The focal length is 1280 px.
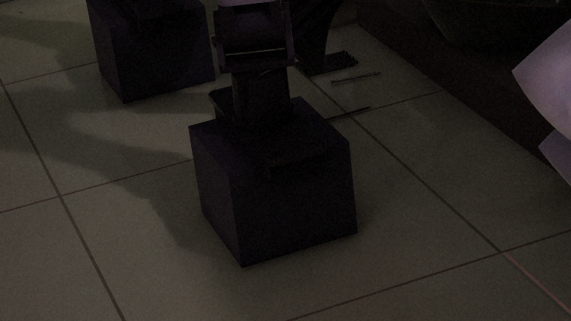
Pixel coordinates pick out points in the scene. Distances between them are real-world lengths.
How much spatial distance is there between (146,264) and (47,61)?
2.193ft

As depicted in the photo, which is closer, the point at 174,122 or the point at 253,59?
the point at 253,59

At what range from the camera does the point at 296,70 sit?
6.123 feet

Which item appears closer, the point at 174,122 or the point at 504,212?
the point at 504,212

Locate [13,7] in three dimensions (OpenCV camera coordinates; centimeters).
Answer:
(-47.8, -26.8, 224.3)

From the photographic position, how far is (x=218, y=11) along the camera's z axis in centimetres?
134.4

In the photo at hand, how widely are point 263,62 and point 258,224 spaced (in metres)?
0.174

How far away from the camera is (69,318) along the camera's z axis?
4.445 ft

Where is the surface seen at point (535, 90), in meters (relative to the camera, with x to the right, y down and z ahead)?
(0.265, -0.074, 1.354)

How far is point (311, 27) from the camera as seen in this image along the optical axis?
62.76 inches

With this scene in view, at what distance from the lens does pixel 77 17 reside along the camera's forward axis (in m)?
2.164

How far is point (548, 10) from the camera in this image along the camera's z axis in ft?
5.147

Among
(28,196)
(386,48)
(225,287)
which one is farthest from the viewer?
(386,48)

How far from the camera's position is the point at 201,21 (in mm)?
1816

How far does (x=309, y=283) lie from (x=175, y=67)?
1.856 ft

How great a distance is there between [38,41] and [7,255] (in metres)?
0.677

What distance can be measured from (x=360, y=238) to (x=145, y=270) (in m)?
0.243

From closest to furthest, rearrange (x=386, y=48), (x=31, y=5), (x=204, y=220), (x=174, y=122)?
(x=204, y=220), (x=174, y=122), (x=386, y=48), (x=31, y=5)

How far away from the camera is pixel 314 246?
4.687 ft

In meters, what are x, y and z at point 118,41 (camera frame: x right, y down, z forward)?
(-0.232, -0.165, 1.781)

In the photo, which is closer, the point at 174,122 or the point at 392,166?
the point at 392,166

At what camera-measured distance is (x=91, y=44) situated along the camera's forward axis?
2045mm

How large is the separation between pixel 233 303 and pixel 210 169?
6.34 inches
